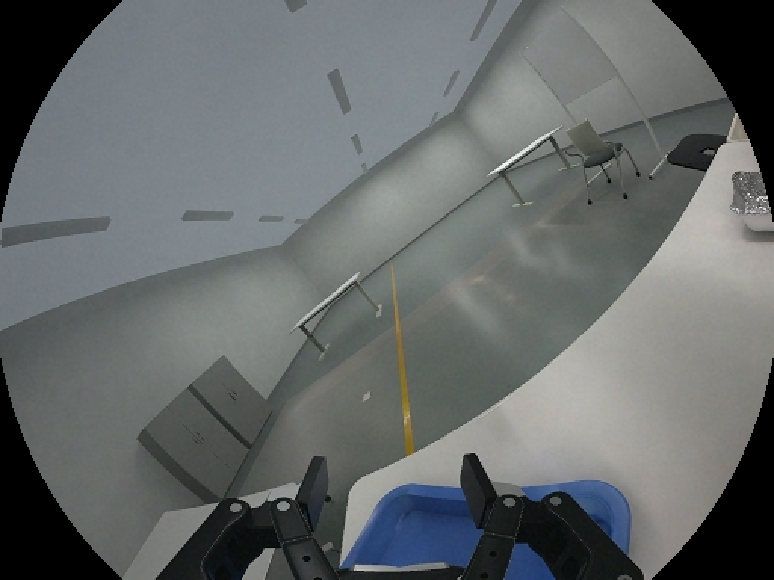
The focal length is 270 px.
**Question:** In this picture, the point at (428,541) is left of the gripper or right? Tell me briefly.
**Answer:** Confirmed: right.

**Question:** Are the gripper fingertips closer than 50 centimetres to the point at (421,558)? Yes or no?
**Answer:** Yes.

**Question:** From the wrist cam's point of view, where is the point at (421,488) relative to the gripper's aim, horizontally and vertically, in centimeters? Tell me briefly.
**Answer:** 3.6 centimetres right and 14.5 centimetres down, then it's aligned.

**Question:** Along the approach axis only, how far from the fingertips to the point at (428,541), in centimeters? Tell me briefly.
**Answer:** Approximately 8.0 centimetres.

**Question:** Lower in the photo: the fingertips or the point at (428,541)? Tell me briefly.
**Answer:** In the photo, the point at (428,541) appears lower than the fingertips.

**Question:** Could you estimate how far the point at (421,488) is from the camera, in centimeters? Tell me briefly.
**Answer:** Depth: 25.9 centimetres.

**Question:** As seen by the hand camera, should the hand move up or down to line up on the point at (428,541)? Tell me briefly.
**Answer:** Down, toward the point at (428,541).

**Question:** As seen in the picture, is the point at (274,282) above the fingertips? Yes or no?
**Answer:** Yes.

